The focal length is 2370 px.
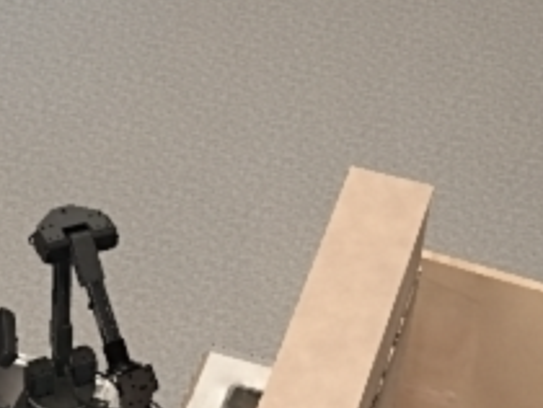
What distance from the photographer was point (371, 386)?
290.0 cm

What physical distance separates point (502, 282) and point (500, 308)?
50mm

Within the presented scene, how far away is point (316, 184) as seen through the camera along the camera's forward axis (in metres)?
4.771

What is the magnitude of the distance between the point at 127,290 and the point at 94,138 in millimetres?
446

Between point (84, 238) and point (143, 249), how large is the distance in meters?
1.551

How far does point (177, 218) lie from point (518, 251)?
67.4cm

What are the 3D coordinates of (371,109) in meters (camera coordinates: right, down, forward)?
(0.208, -0.197, 4.960)

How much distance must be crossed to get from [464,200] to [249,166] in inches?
17.20

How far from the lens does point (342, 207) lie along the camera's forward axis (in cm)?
305.9

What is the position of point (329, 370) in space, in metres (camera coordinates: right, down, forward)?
(0.070, 0.200, 2.840)

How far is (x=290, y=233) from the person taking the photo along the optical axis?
465.7cm

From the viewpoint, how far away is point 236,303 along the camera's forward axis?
450.0cm

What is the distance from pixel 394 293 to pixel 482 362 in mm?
548

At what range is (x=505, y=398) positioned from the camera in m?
3.492

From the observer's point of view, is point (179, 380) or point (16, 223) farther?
point (16, 223)

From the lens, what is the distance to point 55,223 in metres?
3.057

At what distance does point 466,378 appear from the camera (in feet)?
11.452

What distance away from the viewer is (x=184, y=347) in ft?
14.443

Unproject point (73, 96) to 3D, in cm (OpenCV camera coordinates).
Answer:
(-41.0, -22.2, 491.3)
